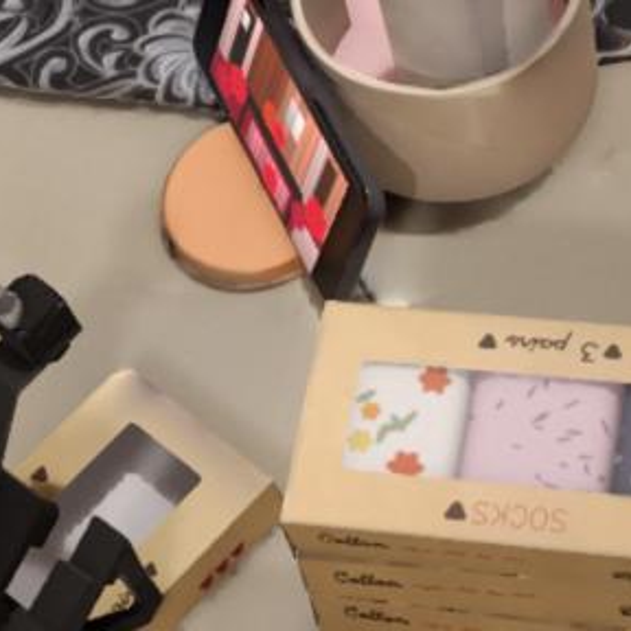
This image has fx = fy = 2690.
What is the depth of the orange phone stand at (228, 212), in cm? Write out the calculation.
Real size ≈ 5.1 cm
Endpoints: (171, 242), (266, 193)
Size in the image = √((266 - 171)² + (242 - 193)²) = 107 px
Distance = focal length × real size / size in the image = 2690 × 5.1 / 107 = 128.2 cm
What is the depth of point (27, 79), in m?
1.339
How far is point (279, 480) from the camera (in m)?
1.213
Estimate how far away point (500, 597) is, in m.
1.031
